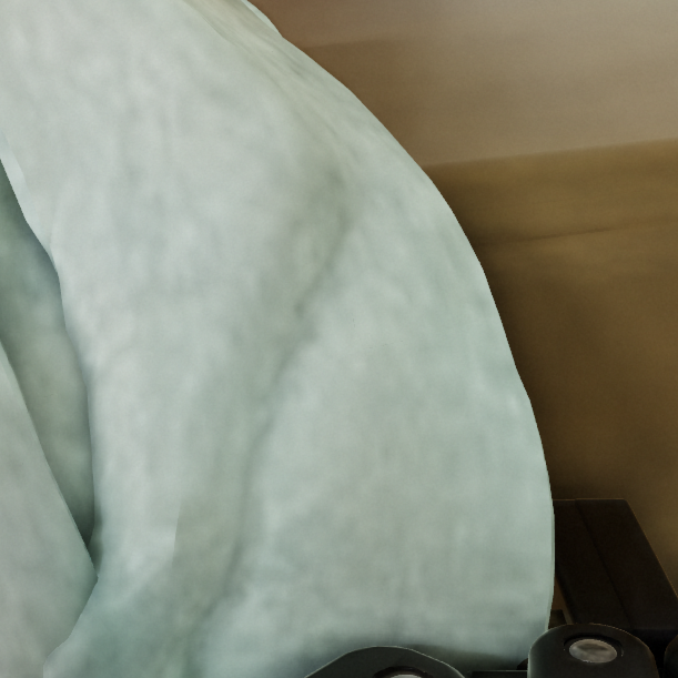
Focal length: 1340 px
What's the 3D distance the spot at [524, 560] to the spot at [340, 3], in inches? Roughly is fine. Roughly 12 inches
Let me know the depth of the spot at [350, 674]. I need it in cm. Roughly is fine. Roughly 12 centimetres
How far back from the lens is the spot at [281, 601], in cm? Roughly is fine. Roughly 12 centimetres
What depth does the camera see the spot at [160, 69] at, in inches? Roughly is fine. Roughly 5 inches
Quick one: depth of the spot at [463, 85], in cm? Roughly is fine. Roughly 24 centimetres
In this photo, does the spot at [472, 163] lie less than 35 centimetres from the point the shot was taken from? Yes
